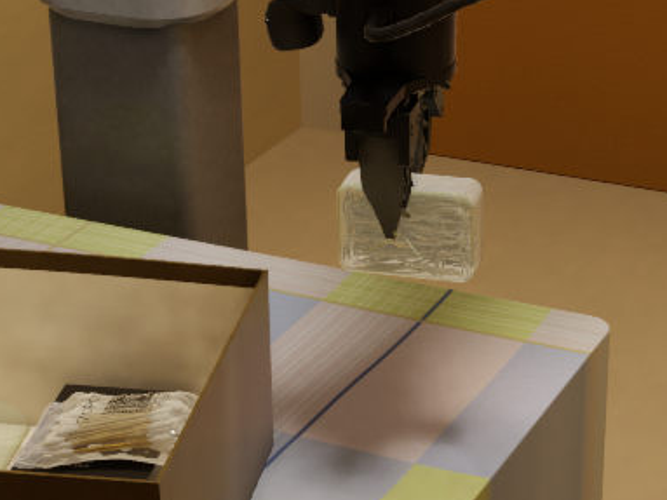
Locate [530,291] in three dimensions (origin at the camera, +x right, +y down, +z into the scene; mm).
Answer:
(306, 65, 3068)

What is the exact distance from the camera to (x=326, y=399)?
1.243 meters

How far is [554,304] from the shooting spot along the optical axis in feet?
9.932

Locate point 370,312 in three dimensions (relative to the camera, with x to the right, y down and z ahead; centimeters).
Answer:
(2.5, 4.3, 135.4)

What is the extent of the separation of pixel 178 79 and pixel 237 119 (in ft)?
0.326

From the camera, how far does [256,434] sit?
114.1 centimetres

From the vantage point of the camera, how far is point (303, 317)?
1.349 m

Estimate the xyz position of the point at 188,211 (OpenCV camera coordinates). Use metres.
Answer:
(-0.111, -0.030, 1.526)

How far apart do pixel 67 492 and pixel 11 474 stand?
0.028 m

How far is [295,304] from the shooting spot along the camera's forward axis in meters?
1.369

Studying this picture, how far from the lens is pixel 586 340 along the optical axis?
1.310 metres

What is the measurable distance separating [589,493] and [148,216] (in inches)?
16.47

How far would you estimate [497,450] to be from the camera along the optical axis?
1181mm

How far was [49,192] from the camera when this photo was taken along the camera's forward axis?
3.000 m

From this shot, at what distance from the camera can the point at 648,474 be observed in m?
2.562
